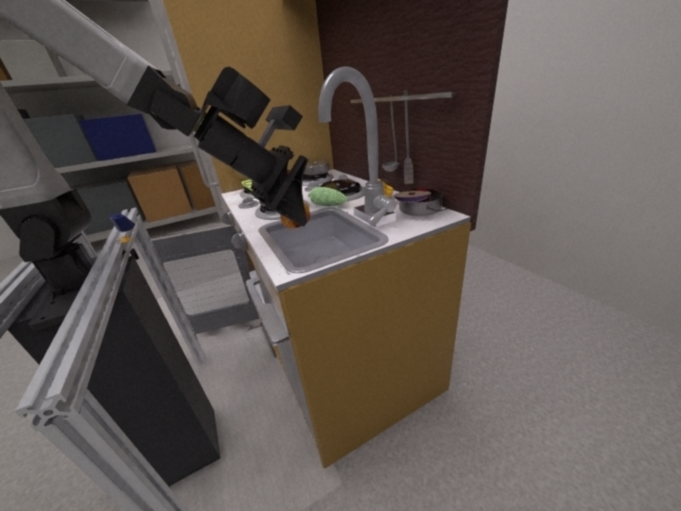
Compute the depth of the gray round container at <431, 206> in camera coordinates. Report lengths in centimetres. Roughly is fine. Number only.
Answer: 54
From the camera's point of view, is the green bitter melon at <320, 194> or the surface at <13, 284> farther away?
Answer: green bitter melon at <320, 194>
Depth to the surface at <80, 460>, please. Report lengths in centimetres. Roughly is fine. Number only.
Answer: 27
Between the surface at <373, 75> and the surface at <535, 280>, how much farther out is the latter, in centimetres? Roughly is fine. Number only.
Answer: 49
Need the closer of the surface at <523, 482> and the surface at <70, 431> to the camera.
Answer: surface at <70, 431>
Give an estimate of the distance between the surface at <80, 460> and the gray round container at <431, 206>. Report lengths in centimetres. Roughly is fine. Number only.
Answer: 58
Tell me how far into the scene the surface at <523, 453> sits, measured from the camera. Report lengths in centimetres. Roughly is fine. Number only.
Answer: 63
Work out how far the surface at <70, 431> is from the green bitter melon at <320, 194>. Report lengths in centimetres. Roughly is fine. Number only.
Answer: 52
